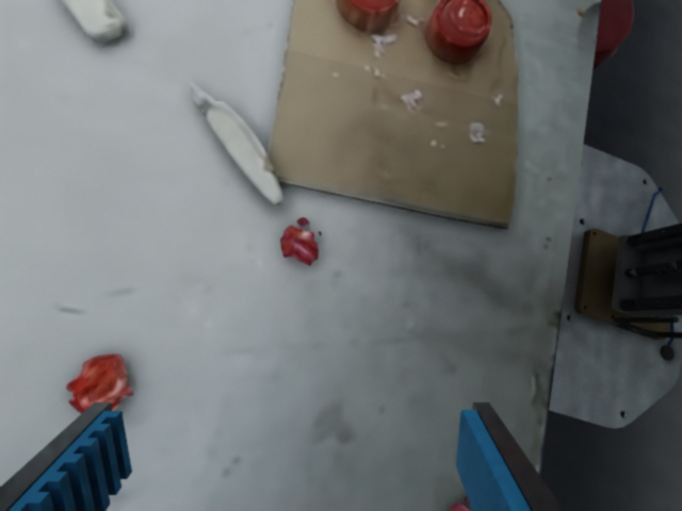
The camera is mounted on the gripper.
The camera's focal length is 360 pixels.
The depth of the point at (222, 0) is 21.4 cm.
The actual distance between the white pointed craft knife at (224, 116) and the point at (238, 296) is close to 9.5 cm.
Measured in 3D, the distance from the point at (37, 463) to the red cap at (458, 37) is 26.2 cm.
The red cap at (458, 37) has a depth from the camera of 22.0 cm.
